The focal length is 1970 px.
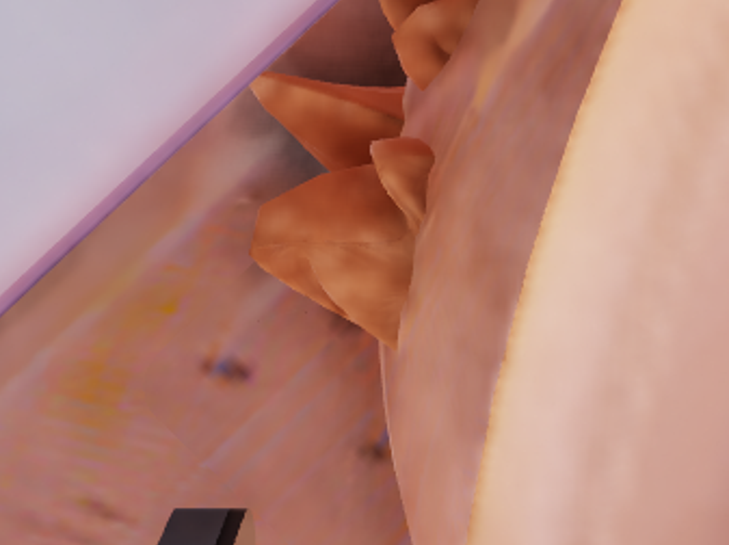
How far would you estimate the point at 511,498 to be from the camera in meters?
0.14

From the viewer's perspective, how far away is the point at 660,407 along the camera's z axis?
130 mm

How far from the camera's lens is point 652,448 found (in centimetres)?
13.1

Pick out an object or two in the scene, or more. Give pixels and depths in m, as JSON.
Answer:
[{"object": "orange-brown pointed cloth", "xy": [364, 245], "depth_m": 0.250}]

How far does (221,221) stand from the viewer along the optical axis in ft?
0.92

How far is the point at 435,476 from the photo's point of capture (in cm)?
24.6

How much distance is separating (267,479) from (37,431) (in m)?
0.04

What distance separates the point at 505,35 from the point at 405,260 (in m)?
0.04

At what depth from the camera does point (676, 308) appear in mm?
129

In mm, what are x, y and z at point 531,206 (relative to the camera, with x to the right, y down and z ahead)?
(18, -7, 210)

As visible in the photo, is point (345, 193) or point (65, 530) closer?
point (345, 193)

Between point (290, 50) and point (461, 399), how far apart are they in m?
0.07

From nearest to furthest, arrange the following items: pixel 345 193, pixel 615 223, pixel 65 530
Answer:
pixel 615 223
pixel 345 193
pixel 65 530

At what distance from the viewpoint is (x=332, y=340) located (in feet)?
0.95

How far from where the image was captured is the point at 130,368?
0.927 ft

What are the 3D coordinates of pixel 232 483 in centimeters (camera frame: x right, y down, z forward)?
(-1.9, 3.1, 29.2)

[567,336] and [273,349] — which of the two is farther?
[273,349]
